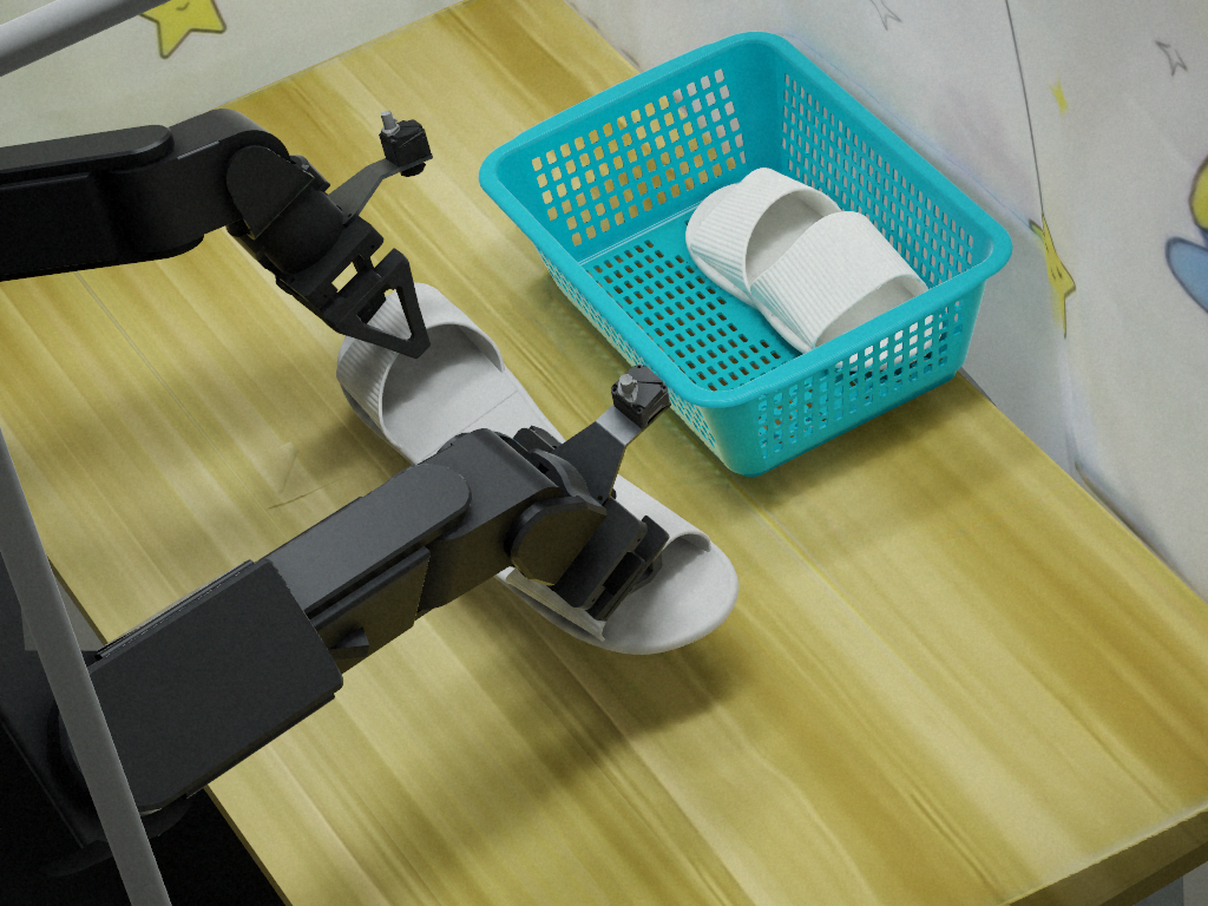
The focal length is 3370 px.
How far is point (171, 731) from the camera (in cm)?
170.4
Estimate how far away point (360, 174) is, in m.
2.258
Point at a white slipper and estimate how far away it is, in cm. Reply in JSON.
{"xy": [733, 214], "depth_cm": 238.8}
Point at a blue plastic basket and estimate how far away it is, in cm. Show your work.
Location: (728, 407)
Endpoints: (624, 357), (877, 118)
Span in pixels = sqrt((877 - 624)^2 + (357 - 118)^2) = 348 px
Real span: about 24.4 cm
Depth = focal length * real span / span in pixels = 3370 * 24.4 / 348 = 236.3 cm
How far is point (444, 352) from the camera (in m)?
2.322
